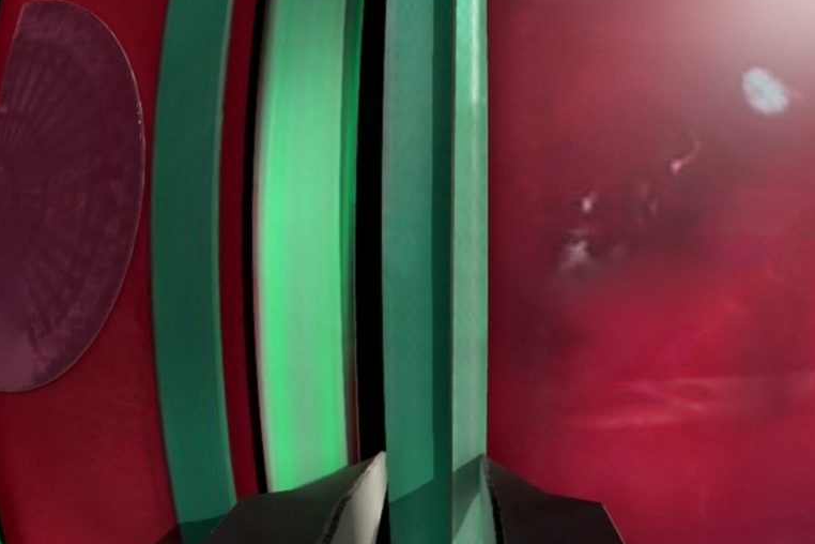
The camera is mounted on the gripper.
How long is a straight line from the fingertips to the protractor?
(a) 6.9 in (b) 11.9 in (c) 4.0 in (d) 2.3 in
(c)
